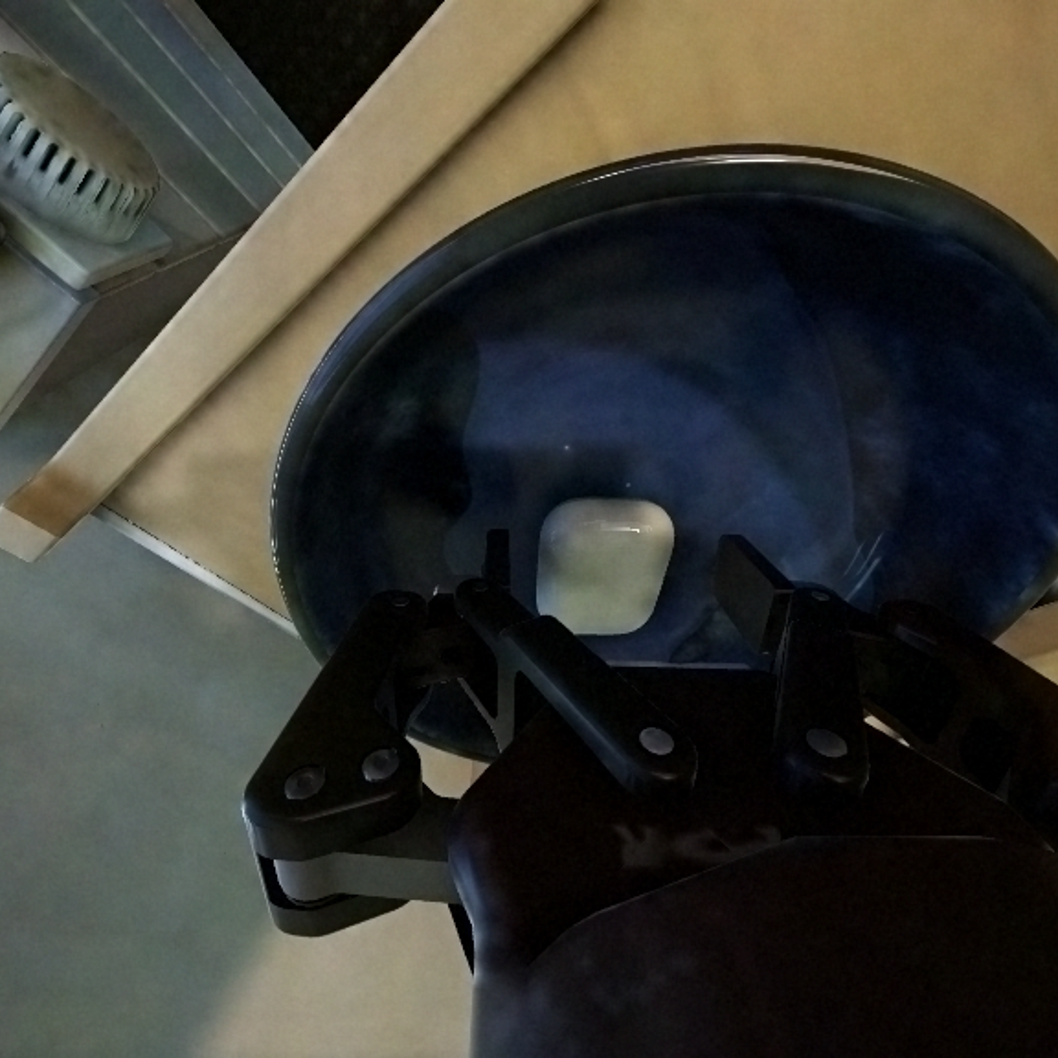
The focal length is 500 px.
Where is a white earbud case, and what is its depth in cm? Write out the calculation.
Pixel: (621, 572)
Opposite edges: (538, 565), (666, 565)
Apparent span = 666 - 538 = 128 px
Physical span: about 4.2 cm
Depth = focal length * physical span / apparent span = 500 * 4.2 / 128 = 16.4 cm
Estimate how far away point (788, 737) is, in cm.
7.3
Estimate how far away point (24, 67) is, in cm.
20.1
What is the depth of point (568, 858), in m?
0.062
